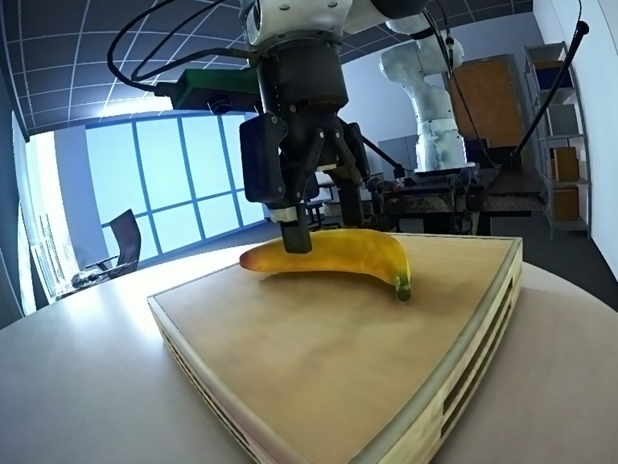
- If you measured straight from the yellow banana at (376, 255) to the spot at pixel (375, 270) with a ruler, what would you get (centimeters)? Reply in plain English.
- It comes to 1.1 cm.
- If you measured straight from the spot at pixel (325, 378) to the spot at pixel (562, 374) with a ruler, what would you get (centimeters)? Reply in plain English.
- About 16.3 cm.
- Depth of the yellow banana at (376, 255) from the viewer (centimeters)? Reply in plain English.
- Roughly 20.7 cm from the viewpoint.
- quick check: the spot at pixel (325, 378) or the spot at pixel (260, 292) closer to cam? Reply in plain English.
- The spot at pixel (325, 378) is closer to the camera.
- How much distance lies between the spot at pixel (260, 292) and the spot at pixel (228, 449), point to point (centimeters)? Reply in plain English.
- I get 13.7 cm.
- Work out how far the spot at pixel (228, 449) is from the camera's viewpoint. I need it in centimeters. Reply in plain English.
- Depth: 13.6 cm.
